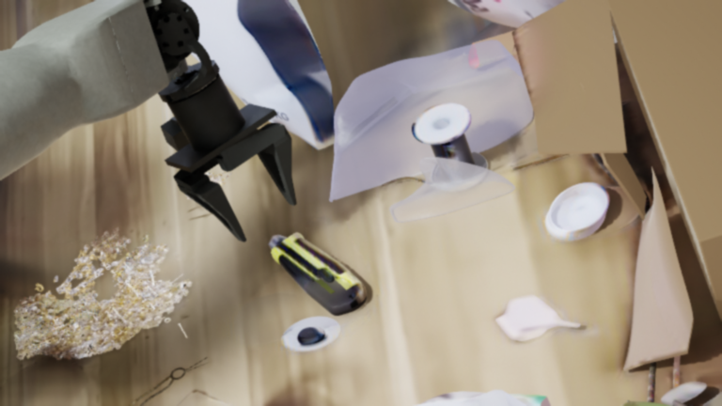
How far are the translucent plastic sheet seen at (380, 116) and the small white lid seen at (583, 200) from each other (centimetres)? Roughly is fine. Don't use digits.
twenty-seven centimetres
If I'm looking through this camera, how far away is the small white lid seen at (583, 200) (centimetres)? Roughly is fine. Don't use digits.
two hundred forty centimetres
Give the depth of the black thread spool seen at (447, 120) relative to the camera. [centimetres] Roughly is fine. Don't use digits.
two hundred forty-seven centimetres
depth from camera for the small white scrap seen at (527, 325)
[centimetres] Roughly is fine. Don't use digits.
two hundred twenty-nine centimetres
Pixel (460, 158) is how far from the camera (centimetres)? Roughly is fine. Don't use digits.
two hundred forty-seven centimetres
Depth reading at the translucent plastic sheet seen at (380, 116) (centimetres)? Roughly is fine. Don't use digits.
two hundred fifty-seven centimetres
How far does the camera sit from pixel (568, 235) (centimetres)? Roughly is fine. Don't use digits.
two hundred thirty-seven centimetres
